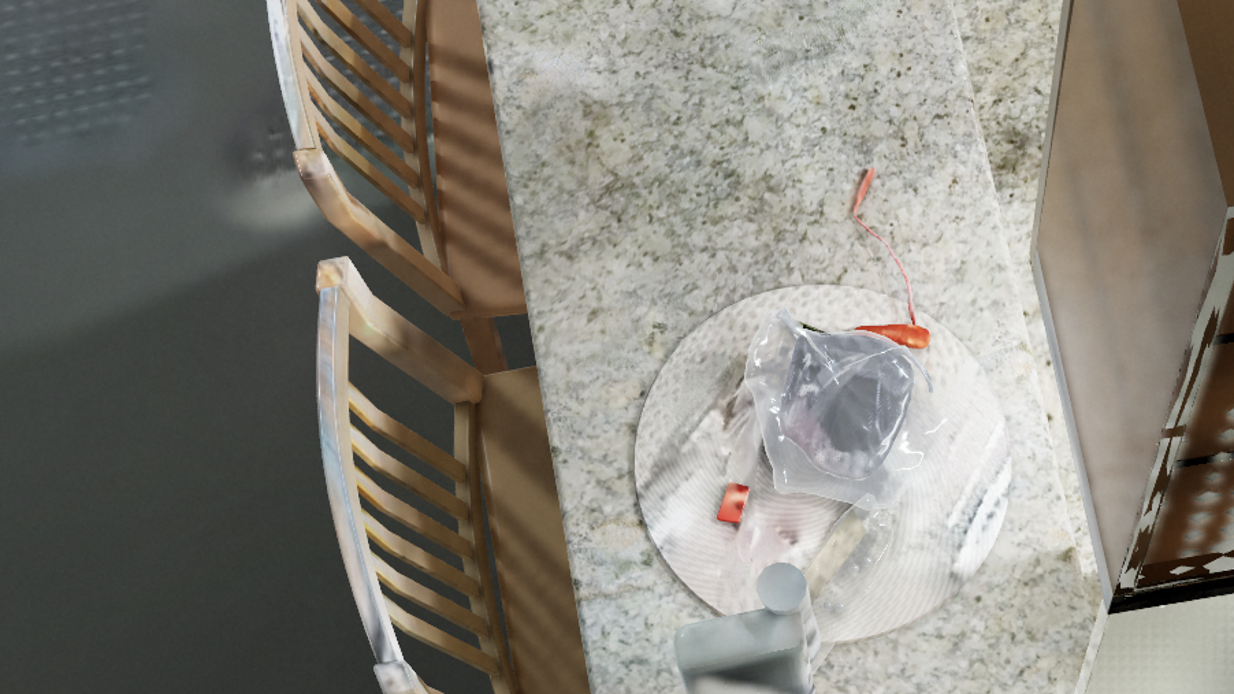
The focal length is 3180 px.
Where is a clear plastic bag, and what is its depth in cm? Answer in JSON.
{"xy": [880, 419], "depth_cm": 318.8}
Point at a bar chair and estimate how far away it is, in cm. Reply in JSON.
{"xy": [478, 210], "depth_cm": 371.2}
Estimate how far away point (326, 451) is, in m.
3.156
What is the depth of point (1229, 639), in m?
2.816
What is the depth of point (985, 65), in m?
3.497
